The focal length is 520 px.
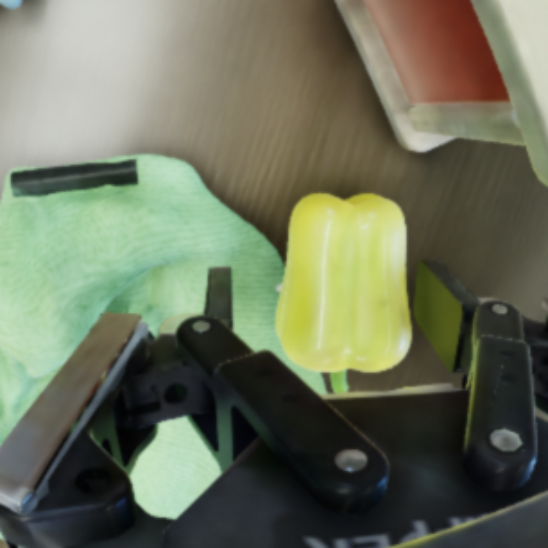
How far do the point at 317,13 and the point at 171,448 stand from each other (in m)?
0.18

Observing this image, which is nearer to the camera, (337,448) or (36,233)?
(337,448)

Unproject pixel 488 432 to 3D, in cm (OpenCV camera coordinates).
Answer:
(3.5, 2.6, 7.7)

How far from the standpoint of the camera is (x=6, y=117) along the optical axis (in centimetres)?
17.2

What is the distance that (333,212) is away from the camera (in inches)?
6.07

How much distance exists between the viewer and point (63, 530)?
0.07 m

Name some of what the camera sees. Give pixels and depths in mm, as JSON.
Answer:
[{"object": "yellow pepper", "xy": [348, 248], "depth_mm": 155}]

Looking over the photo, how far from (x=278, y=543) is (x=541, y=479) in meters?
0.04

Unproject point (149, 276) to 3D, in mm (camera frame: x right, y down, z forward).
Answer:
(-46, 1, 190)

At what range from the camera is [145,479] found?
205mm

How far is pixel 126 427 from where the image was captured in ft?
0.38

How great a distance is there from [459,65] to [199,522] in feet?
0.35

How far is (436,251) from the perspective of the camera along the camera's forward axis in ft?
0.64

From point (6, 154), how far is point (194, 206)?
0.08 metres

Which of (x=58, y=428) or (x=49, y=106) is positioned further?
(x=49, y=106)

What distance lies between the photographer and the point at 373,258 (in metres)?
0.16

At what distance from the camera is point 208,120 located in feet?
0.58
